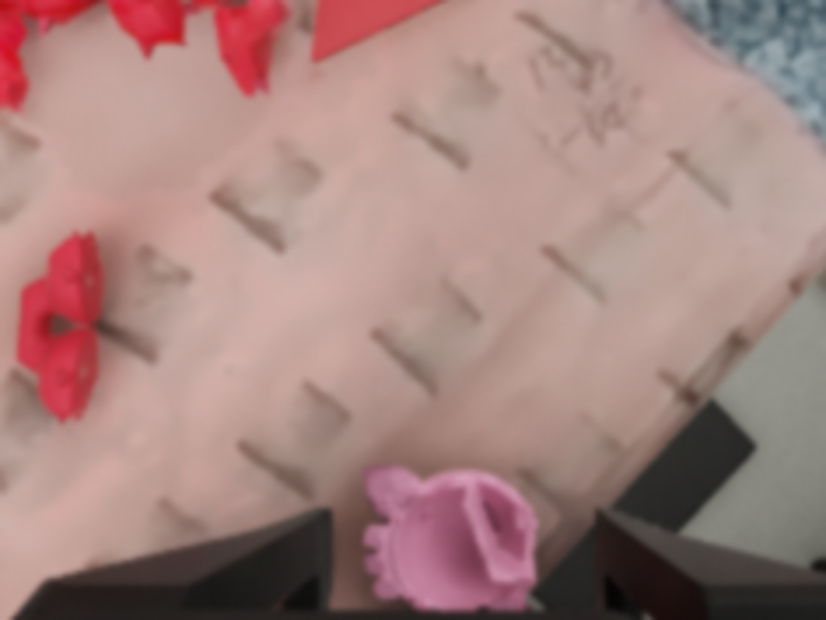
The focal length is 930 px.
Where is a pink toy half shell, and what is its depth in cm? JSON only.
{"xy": [449, 516], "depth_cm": 18.1}
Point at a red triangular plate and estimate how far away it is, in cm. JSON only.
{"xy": [348, 12], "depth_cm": 18.9}
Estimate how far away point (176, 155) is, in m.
0.185
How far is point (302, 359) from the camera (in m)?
0.184
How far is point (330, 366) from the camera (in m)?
0.184
